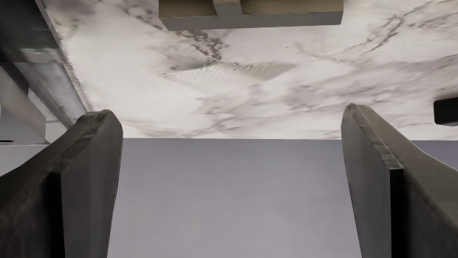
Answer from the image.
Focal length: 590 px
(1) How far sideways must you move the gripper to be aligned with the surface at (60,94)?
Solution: 8.1 centimetres to the left
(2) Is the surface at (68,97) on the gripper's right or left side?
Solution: Left
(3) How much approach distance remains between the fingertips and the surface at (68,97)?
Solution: 7.4 centimetres
